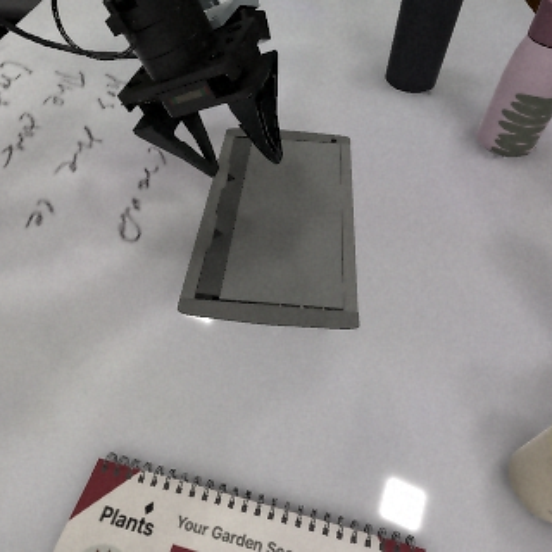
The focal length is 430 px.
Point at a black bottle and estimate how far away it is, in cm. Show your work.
Location: (420, 54)
Edge pixels: (395, 33), (446, 50)
Apparent size = sqrt((446 - 395)**2 + (50 - 33)**2) = 54 px
Actual size ~ 7.0 cm
Distance from the camera = focal length * actual size / apparent size = 430 * 7.0 / 54 = 55.7 cm
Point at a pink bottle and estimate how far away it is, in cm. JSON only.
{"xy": [533, 76], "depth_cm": 44.2}
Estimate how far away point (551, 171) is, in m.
0.501
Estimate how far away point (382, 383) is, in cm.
32.7
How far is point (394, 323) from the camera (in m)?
0.362
